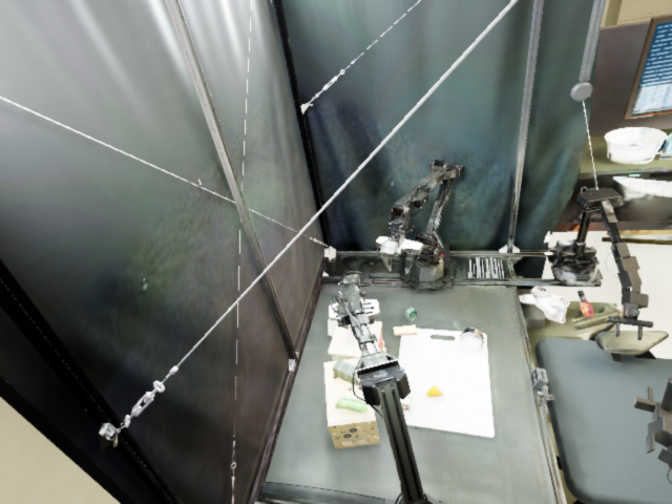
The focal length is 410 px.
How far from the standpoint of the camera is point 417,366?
1323 millimetres

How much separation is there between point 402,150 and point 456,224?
395mm

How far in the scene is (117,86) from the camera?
0.632m

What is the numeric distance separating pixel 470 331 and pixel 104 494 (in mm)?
1498

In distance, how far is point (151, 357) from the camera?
2.289ft

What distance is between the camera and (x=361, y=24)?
127.1 cm

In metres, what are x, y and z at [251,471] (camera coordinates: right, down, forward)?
(-0.228, 0.590, 1.083)

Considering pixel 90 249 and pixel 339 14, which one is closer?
pixel 90 249

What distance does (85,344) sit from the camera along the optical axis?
561 millimetres

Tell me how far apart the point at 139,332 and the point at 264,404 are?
1.970 feet

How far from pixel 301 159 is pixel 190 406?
998mm

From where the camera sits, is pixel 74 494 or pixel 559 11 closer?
pixel 559 11

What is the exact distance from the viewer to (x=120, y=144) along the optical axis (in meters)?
0.634

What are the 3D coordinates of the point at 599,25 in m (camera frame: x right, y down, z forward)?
(0.644, -0.556, 1.040)

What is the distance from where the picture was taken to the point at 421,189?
1.376 meters

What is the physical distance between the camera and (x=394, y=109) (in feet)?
4.631

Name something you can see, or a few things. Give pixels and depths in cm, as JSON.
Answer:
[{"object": "white tub", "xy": [631, 138], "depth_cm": 177.0}, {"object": "white board", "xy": [455, 379], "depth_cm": 126.9}]
